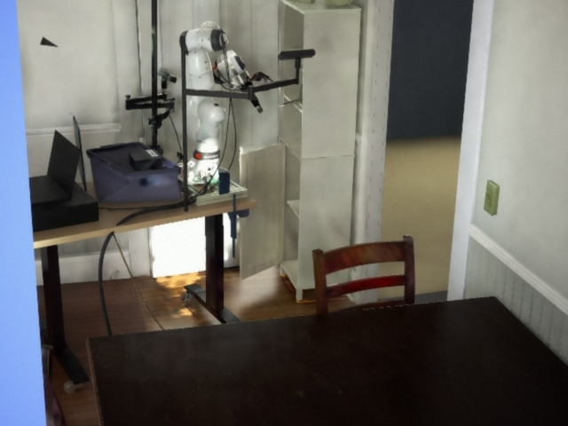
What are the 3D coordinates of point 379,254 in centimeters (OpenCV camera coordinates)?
(36.3, 15.7, 340.8)

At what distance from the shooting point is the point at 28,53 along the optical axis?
181.73 inches

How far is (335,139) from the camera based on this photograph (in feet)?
15.233

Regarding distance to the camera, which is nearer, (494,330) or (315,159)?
(494,330)

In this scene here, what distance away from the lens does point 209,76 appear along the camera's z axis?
4.155 m

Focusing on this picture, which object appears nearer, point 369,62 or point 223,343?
point 223,343

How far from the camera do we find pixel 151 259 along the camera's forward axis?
5125 millimetres

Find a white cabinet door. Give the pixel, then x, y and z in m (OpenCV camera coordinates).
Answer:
(266, 249), at (-0.098, 0.209, 5.078)

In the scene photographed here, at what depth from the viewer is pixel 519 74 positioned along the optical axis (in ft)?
10.265

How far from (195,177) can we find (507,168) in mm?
1605

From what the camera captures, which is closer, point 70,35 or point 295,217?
point 70,35

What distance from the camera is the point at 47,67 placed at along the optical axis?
4.665 meters

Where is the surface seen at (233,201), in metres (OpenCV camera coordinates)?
(-0.231, -0.051, 4.134)

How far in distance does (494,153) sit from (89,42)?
2.336 m

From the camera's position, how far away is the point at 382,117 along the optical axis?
4.495 m

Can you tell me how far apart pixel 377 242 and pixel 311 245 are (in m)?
1.442

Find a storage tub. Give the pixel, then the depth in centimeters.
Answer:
[149, 185], 408.8 centimeters

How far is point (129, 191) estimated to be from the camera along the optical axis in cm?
408.4

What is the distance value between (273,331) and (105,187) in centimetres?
142.5

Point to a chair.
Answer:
(402,248)
